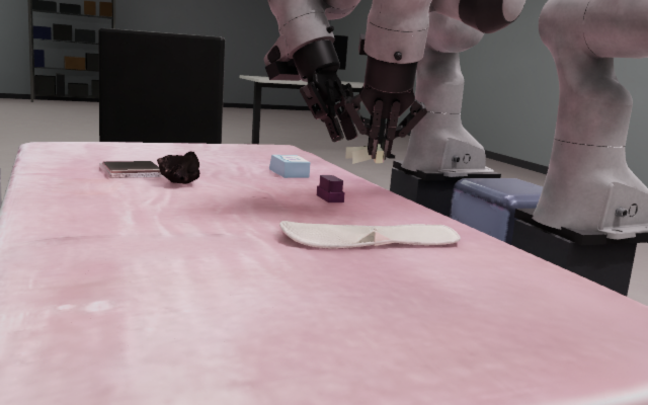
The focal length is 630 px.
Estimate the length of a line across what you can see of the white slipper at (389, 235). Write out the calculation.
Real size ~ 26.3 cm
Edges: (285, 234), (460, 237)
Size in the image = sqrt((460 - 285)**2 + (237 - 234)**2) = 175 px
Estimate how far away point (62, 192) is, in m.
1.062
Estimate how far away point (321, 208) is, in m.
1.090
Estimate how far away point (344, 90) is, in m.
1.145
